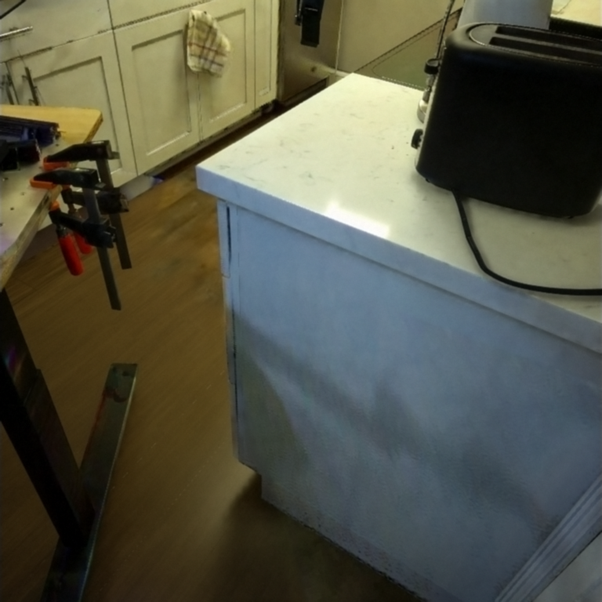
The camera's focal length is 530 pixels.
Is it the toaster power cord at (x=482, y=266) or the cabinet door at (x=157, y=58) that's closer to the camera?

toaster power cord

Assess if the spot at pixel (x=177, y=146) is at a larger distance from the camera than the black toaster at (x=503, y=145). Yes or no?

yes

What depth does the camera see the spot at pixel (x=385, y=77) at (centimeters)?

108.1

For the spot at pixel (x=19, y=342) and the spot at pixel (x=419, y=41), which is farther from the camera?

spot at pixel (x=419, y=41)

